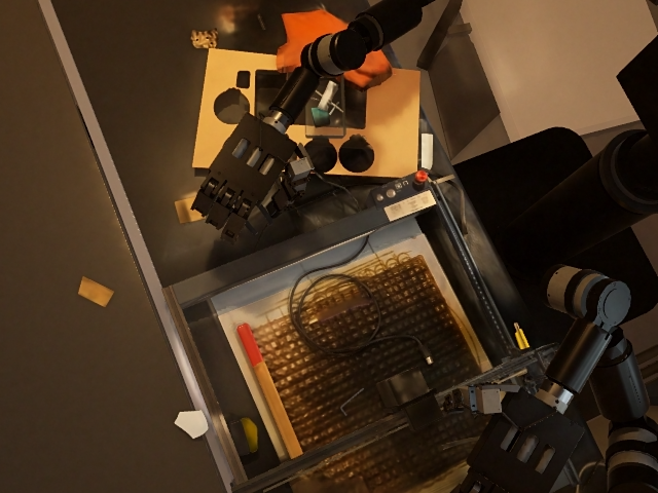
How far off is the brown woven mat located at (411,295) from whoever took this picture?
Approximately 1.33 meters.
How far does the camera sit from the wooden board located at (397,144)?
Approximately 1.37 meters.
Is the long thin cable located at (425,351) nearer to the point the photo was taken from than the spot at pixel (642,463)? Reply YES or NO.
NO.
Work out how far the tape measure located at (248,429) is from the camera's viewpoint.
Approximately 1.21 meters.
Find the distance between the spot at pixel (546,36) and the camera.
Approximately 2.35 meters.
Give the 3D distance separating the wooden board located at (397,144) and the long thin cable located at (425,351).
Approximately 0.42 meters.
dist the brown woven mat located at (411,295) to the tape measure located at (248,429)?
Approximately 0.40 meters.
